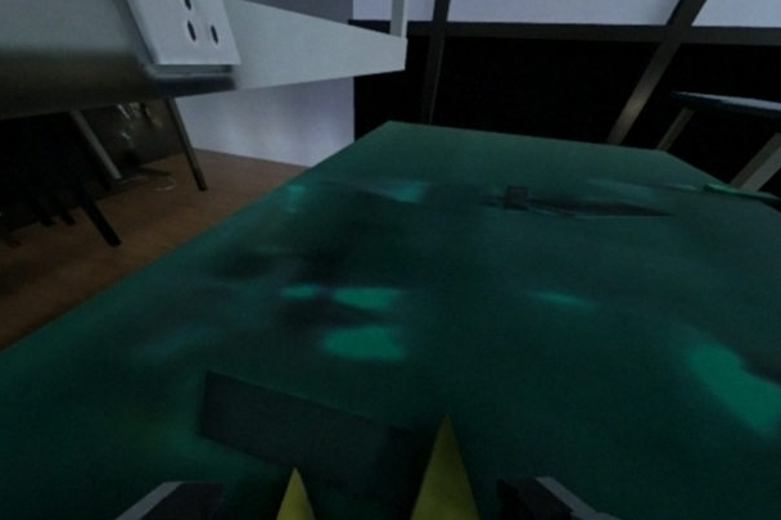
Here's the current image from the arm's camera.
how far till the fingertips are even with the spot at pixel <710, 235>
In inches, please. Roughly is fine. 6 inches.
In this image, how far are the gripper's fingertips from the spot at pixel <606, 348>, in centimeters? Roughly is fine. 15 centimeters.
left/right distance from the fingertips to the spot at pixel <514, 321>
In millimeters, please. 91 millimeters right.
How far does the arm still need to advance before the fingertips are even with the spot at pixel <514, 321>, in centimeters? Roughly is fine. 7 centimeters.
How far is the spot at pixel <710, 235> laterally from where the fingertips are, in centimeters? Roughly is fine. 33 centimeters right.
